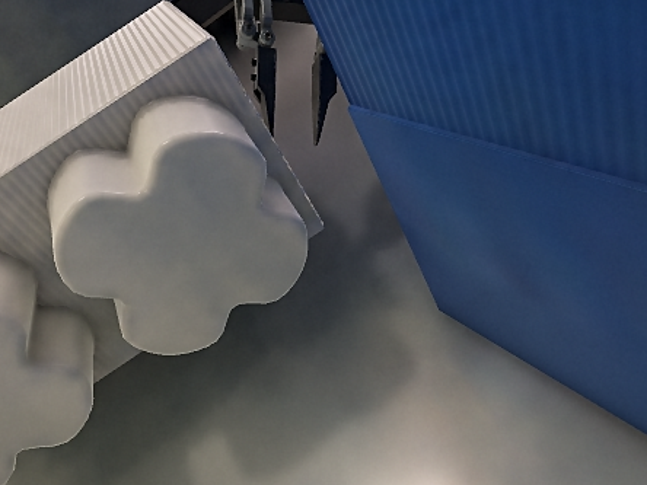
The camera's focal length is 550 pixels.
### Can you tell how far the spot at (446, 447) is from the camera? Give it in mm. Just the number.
289

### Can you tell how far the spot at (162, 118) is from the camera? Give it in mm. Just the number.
273

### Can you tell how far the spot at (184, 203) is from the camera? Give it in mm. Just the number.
268

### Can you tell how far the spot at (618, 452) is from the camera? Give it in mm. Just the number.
258

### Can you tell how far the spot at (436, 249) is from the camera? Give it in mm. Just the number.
283

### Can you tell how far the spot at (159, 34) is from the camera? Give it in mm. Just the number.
341

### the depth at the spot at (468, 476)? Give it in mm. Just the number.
275

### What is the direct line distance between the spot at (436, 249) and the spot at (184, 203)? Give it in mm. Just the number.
129

